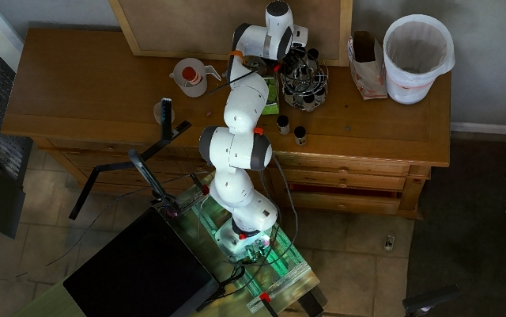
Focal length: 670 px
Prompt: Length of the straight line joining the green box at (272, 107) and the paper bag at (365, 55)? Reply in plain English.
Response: That's roughly 0.41 meters.

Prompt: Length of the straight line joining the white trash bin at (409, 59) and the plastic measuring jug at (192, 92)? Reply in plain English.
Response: That's roughly 0.86 meters.

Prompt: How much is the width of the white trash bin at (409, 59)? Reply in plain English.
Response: That'd be about 0.24 meters.

